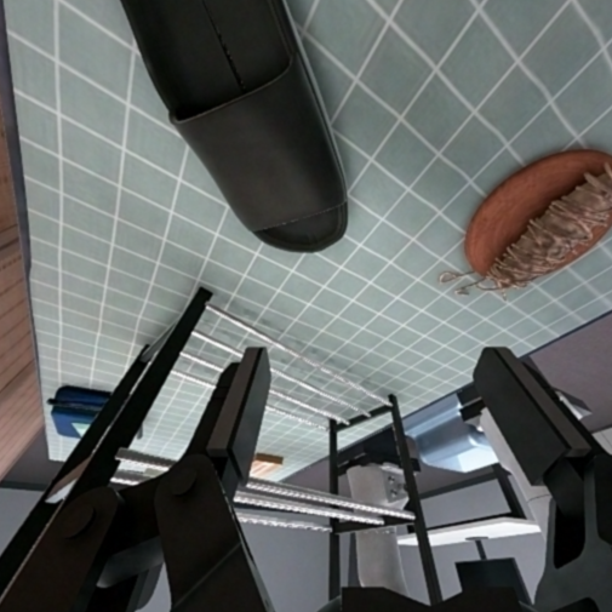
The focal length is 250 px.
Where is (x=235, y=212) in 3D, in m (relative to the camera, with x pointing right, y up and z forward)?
(-0.057, 0.086, 0.213)

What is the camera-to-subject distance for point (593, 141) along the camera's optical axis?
17.2 centimetres

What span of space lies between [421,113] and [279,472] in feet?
3.47

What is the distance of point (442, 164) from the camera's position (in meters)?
0.20

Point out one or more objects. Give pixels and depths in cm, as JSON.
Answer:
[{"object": "blue case", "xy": [92, 400], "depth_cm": 55.0}, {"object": "shoe rack", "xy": [70, 480], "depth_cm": 25.4}]

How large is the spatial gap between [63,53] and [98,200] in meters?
0.12

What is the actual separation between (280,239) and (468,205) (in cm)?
19.7

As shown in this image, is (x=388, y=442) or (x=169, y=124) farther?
(x=388, y=442)

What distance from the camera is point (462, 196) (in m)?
0.22

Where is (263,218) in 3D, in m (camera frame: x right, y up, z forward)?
(-0.033, 0.079, 0.206)

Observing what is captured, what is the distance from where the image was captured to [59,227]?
0.946ft

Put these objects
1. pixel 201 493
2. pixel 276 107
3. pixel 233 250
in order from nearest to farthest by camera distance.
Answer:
pixel 201 493
pixel 276 107
pixel 233 250

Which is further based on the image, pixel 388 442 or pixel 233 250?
pixel 388 442

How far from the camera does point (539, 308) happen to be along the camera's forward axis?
320mm

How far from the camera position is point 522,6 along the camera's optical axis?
0.12 m

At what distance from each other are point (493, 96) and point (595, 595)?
0.27 metres

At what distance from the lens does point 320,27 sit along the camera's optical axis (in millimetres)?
146

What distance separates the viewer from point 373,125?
7.25 inches
